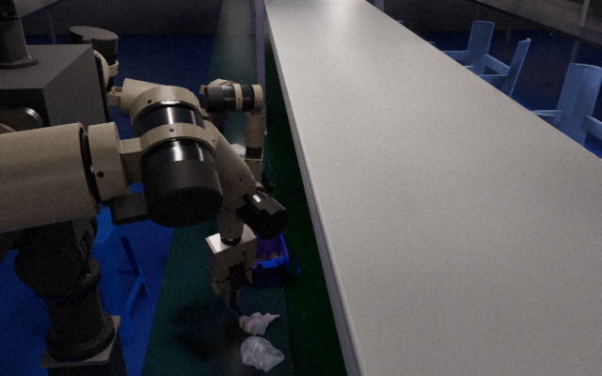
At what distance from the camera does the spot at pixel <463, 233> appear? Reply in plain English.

Looks like 0.537 m.

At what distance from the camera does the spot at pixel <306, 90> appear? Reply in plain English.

Looks like 0.976 m.

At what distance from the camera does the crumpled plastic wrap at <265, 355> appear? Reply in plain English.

Looks like 1.000 m.

